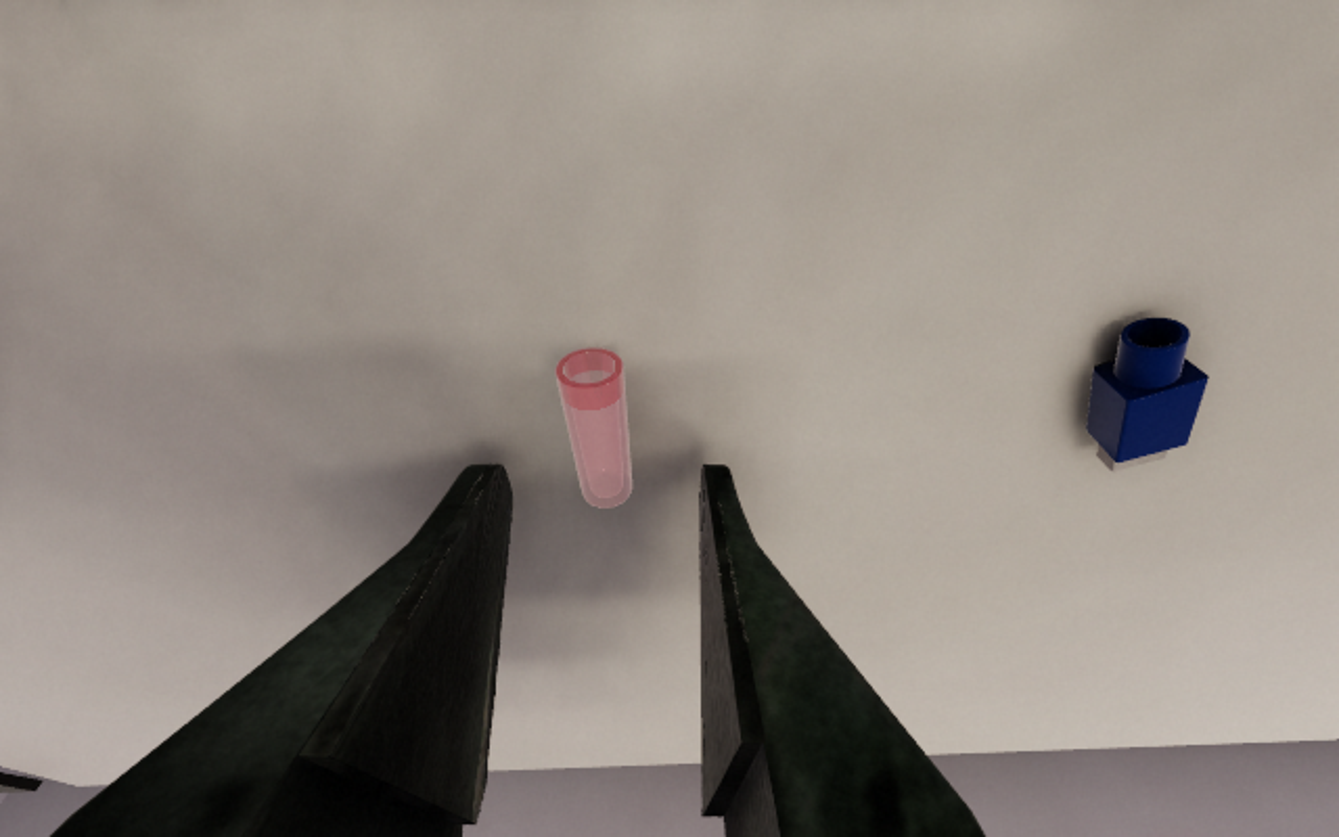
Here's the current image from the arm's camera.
What is the depth value of the clear pink pen cap @ (599,427)? No need to be exact. Tell me briefly.
Answer:
Along the camera's viewing axis, the clear pink pen cap @ (599,427) is 10 centimeters out.
